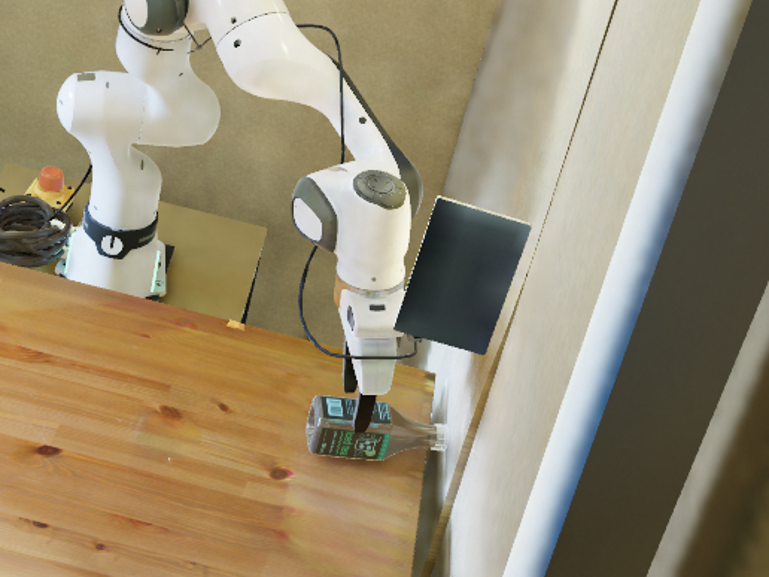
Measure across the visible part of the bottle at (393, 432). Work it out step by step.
Real size ≈ 19.4 cm
Edge pixels: (307, 423), (448, 439)
Apparent size = √((448 - 307)² + (439 - 423)²) = 142 px
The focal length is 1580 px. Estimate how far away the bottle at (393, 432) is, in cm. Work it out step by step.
Depth = focal length × real size / apparent size = 1580 × 19.4 / 142 = 215.9 cm
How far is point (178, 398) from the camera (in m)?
2.170
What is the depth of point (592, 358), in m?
1.046
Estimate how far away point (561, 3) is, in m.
2.159
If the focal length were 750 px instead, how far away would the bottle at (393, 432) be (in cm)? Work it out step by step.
Depth = focal length × real size / apparent size = 750 × 19.4 / 142 = 102.5 cm
